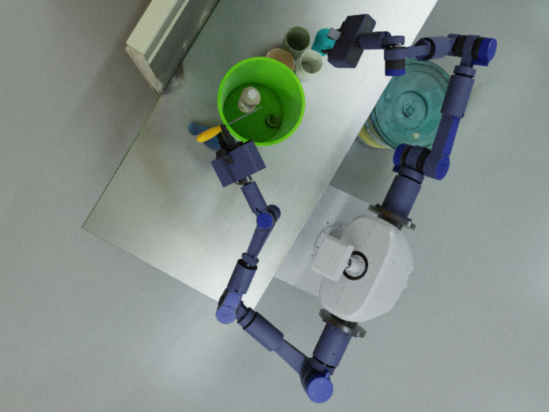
- the off-white cylindrical container seen at x=312, y=64 depth value: 6.2 feet
- viewer distance to the olive cylindrical container seen at x=297, y=35: 6.0 feet
- pixel x=137, y=147 range from camera: 6.1 feet
- pixel x=246, y=56 depth estimate: 6.2 feet
